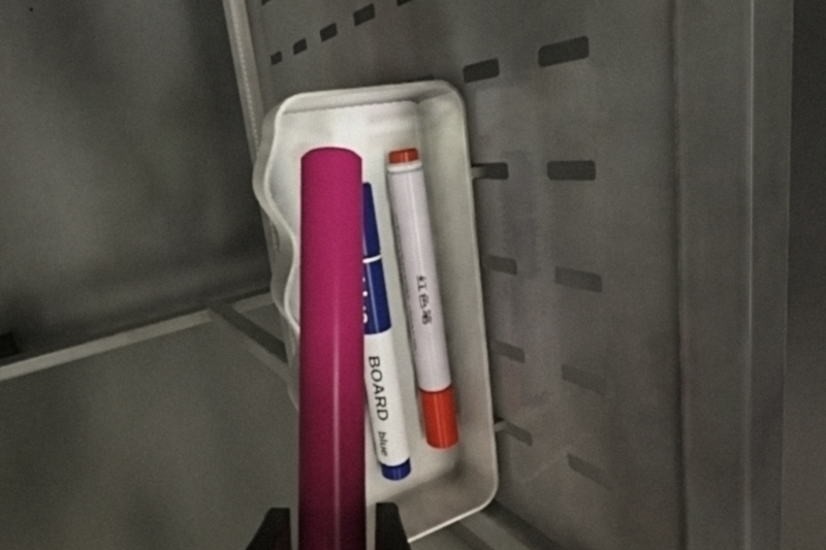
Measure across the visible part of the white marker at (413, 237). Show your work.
Real span ≈ 11.1 cm
Endpoints: (402, 148), (434, 390)
Span in pixels = sqrt((434 - 402)^2 + (390 - 148)^2) = 244 px
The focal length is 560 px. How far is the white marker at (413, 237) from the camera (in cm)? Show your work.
Depth = focal length * real span / span in pixels = 560 * 11.1 / 244 = 25.5 cm
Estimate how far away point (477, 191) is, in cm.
23.9
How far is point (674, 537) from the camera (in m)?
0.194
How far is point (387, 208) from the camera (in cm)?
25.3
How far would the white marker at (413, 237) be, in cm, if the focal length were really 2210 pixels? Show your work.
Depth = focal length * real span / span in pixels = 2210 * 11.1 / 244 = 100.5 cm
